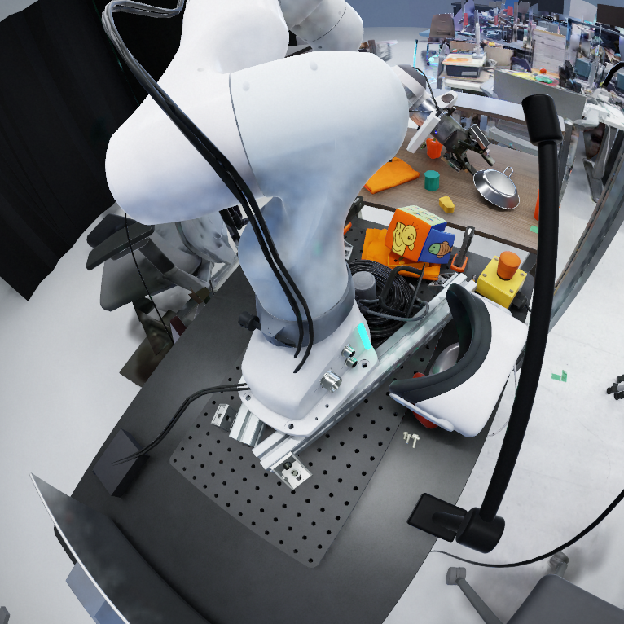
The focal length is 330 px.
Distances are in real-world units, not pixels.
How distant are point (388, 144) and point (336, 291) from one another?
17.2cm

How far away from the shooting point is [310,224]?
10.25 inches

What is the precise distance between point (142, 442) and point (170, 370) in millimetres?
157

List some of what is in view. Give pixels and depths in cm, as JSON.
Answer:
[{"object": "silver metal pan", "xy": [485, 183], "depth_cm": 67.8}, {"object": "office chair", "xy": [553, 608], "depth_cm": 35.0}, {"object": "white headset", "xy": [469, 387], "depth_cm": 35.8}, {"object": "colorful toy cube", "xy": [415, 235], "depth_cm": 55.3}]

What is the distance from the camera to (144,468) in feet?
1.690

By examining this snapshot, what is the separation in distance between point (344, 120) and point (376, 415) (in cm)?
41.3

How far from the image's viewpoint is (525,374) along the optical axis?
188 millimetres

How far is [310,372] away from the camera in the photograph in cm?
39.5

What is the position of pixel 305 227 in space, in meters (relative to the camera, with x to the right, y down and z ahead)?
(-0.006, -0.068, 0.264)

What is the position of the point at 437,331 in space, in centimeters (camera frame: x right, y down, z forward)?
(21.0, 3.4, 53.0)

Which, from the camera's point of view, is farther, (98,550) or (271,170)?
(98,550)

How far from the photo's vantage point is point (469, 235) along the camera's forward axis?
0.599 metres

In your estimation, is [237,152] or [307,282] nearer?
[237,152]

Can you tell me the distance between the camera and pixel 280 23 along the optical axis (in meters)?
0.231

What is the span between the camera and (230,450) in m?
0.506

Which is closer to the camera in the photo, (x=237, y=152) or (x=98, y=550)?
(x=237, y=152)

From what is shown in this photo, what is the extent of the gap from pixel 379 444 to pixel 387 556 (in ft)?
0.568

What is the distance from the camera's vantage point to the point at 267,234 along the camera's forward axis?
0.832ft
